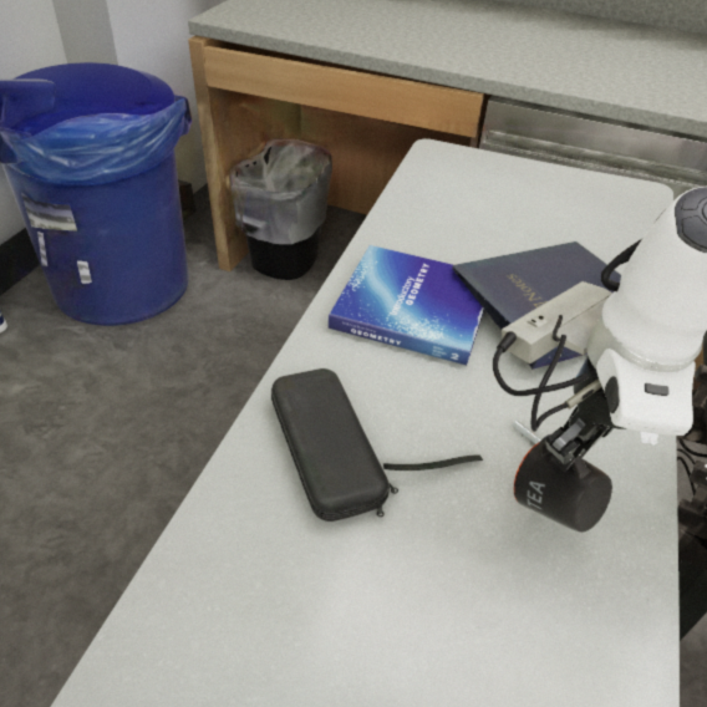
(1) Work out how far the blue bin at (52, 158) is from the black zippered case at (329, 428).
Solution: 1.25 m
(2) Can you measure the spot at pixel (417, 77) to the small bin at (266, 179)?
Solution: 0.81 m
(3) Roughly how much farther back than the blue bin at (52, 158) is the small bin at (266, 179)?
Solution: 0.63 m
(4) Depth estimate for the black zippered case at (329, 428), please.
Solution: 0.90 m
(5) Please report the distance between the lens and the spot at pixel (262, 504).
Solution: 0.86 m
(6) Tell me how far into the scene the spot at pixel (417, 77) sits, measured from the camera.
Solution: 1.67 m
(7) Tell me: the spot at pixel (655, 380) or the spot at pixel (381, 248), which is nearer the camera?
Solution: The spot at pixel (655, 380)
